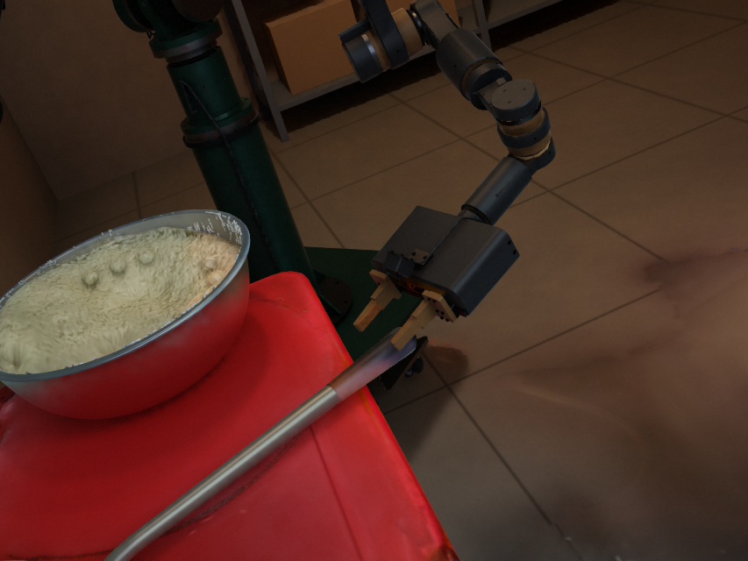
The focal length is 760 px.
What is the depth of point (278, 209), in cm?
140.9
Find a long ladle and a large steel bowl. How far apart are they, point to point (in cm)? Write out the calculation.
Long ladle: at (254, 451), depth ≈ 74.0 cm
Large steel bowl: at (142, 380), depth ≈ 81.7 cm
Offset across the image ≈ 14.2 cm
Depth offset = 81.7 − 74.0 = 7.7 cm
Straight-line distance = √(offset across the image² + depth offset²) = √(14.2² + 7.7²) = 16.2 cm
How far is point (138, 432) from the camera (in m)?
0.865
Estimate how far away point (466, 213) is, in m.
0.840
